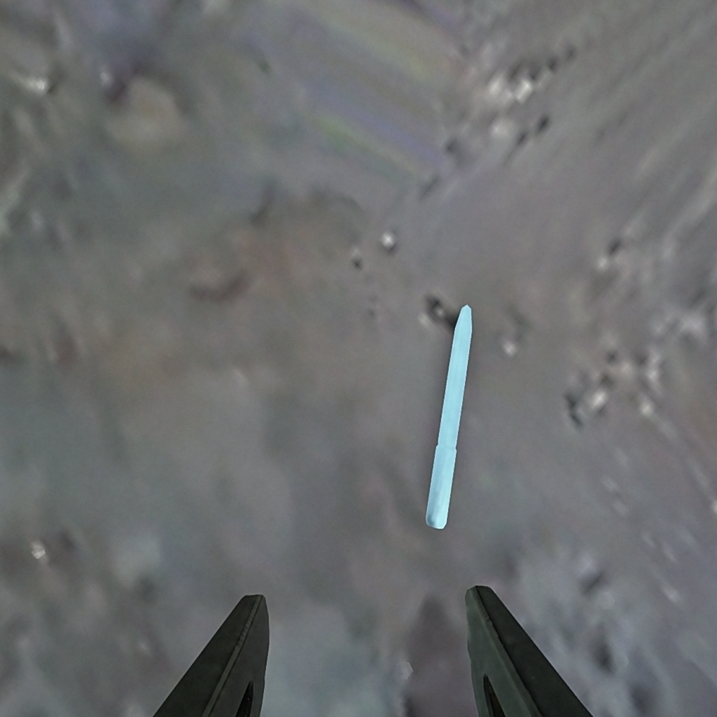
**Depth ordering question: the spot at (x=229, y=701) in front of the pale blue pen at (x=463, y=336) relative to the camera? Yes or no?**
yes

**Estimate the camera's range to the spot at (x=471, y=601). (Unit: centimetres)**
8.3

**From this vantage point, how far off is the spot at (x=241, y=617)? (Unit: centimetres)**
7.7

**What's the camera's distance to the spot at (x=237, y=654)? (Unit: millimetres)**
67

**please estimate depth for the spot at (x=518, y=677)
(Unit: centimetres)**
6.1

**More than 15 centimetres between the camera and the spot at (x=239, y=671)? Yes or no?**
no

